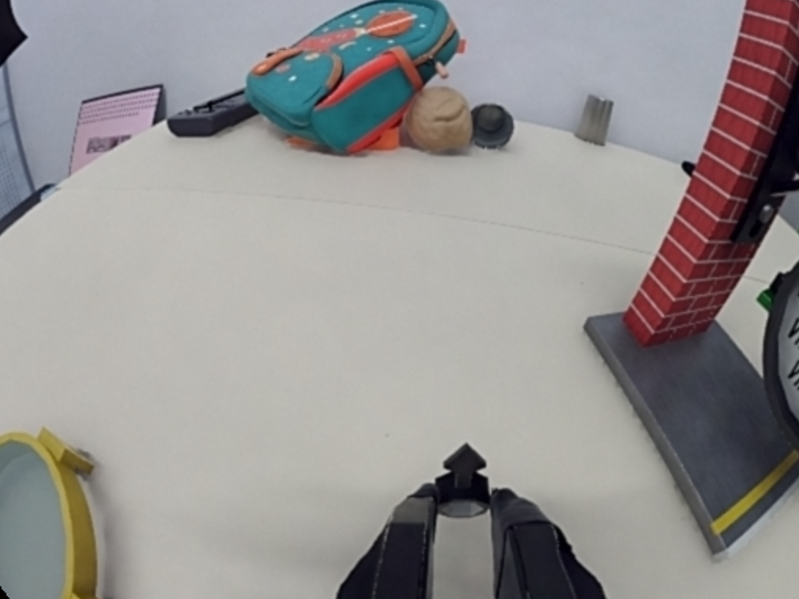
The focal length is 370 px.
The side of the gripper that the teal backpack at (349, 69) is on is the left.
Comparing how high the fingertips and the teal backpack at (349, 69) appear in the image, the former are lower.
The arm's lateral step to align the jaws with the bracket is 0.152 m right.
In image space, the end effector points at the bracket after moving up.
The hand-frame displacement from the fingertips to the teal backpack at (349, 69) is 0.108 m left, 0.266 m up and 0.287 m forward.
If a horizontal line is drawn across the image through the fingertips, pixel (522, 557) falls below it.
